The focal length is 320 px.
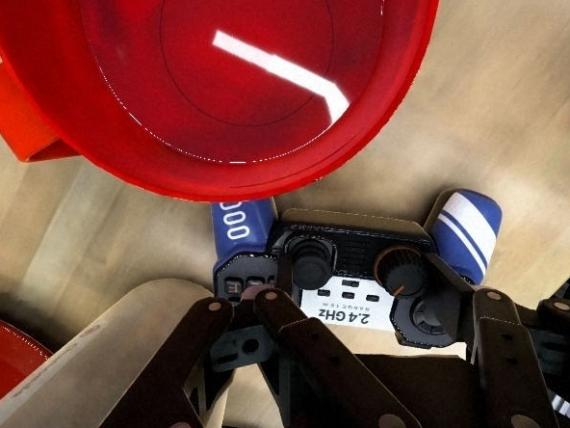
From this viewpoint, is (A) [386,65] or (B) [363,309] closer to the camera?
(A) [386,65]

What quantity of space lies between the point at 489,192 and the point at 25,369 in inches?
12.20

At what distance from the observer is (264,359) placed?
11.1cm

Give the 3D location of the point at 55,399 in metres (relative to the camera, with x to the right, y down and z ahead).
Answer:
(-0.076, 0.061, 0.113)

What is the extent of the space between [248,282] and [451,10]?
173 mm

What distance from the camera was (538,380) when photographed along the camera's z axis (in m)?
0.07

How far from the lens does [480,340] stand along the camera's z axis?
8.4 centimetres

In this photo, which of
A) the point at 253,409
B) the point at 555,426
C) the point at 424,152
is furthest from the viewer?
the point at 253,409

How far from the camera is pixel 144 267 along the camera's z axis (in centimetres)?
21.1

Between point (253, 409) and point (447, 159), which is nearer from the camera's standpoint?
point (447, 159)

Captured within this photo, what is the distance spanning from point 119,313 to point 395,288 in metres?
0.14

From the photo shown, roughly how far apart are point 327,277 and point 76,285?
0.17m

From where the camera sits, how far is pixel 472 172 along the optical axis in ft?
0.60

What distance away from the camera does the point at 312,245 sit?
0.15m

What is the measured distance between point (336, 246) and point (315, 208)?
0.04m

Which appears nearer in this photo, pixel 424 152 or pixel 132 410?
pixel 132 410

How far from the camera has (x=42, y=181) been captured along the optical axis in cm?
19.7

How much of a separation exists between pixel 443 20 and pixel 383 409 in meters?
0.18

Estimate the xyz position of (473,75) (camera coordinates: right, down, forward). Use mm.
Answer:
(102, -75, 167)

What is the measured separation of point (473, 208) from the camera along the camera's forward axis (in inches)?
6.35

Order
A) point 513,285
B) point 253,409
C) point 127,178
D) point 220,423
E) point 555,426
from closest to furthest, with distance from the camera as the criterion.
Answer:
point 555,426, point 127,178, point 220,423, point 513,285, point 253,409

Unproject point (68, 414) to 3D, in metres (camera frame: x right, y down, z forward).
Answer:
(-0.069, 0.063, 0.109)

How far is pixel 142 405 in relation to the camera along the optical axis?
7.2 centimetres
